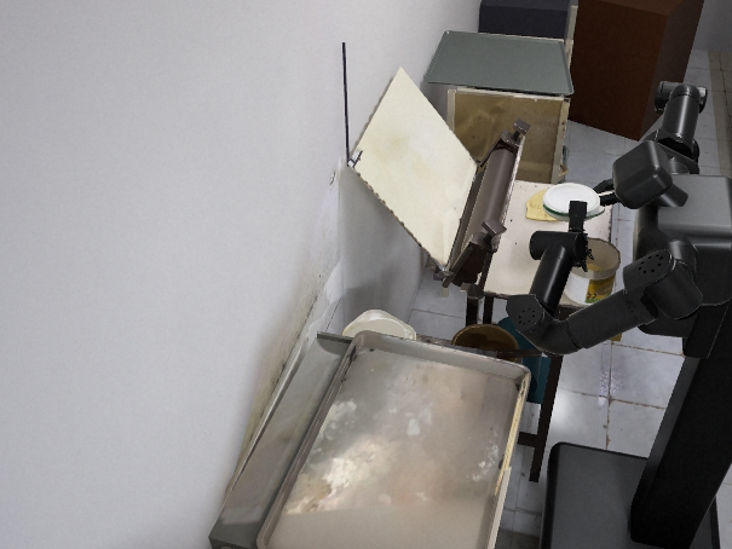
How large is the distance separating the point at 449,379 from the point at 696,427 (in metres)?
0.716

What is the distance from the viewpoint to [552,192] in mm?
2285

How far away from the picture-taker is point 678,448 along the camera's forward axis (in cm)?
210.4

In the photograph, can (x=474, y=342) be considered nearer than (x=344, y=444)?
No

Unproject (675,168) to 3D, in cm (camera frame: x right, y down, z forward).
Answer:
(74.0, -25.3, 179.2)

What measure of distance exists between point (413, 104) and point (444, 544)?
58.10 inches

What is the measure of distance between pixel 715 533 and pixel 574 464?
1.609 feet

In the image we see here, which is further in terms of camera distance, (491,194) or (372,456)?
(491,194)

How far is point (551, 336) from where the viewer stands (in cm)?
167.4

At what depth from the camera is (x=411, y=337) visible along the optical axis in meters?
2.100

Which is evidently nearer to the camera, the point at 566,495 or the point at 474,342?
the point at 474,342

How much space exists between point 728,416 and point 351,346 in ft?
3.308

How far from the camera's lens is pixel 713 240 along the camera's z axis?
1.580m

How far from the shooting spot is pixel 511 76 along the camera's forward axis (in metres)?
2.992

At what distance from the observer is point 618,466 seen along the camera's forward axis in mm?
2675

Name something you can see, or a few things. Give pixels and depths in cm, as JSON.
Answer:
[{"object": "dough sheeter", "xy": [478, 223], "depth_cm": 228.2}, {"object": "large grey baking tray", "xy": [416, 417], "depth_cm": 179.7}]

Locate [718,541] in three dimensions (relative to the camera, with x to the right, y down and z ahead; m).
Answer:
(1.155, 0.875, 2.462)

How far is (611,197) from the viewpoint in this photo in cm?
230.3
